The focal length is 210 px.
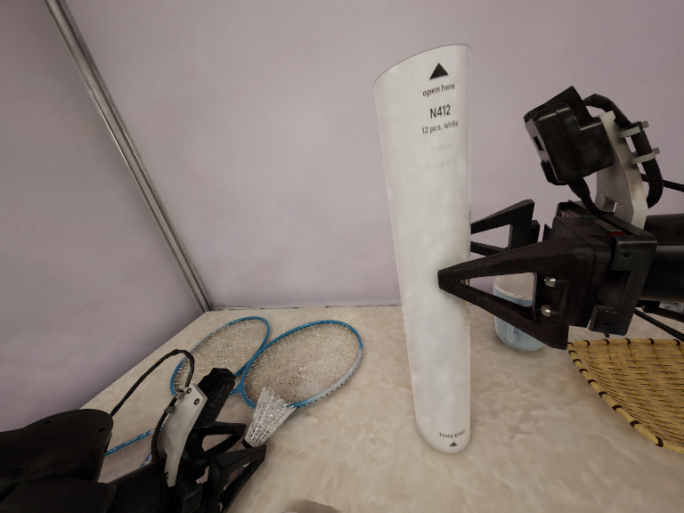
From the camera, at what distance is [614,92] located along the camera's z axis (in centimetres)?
34.3

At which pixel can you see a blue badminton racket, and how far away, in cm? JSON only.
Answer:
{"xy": [263, 345], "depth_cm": 49.6}

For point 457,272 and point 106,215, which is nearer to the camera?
point 457,272

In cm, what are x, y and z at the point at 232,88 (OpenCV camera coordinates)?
(-25.0, -38.2, 48.6)

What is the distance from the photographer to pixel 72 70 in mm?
526

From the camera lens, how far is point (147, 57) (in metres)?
0.51

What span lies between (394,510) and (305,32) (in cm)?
73.5

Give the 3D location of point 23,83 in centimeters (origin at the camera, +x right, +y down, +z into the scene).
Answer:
(-67.7, -36.8, 45.4)

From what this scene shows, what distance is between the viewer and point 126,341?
22.57 inches

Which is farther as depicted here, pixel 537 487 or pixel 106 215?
pixel 106 215

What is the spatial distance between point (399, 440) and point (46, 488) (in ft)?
1.02

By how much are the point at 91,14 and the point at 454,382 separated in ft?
3.37

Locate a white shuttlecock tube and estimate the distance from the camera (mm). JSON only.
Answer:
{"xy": [439, 188], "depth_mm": 150}

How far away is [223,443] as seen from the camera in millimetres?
291

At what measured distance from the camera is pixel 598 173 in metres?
0.15

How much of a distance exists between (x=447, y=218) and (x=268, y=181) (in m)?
0.50

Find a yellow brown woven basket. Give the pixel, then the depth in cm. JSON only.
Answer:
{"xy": [616, 346], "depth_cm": 30.2}

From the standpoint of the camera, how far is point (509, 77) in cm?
36.7

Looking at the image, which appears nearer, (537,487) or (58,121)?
(537,487)

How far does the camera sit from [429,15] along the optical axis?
14.25 inches
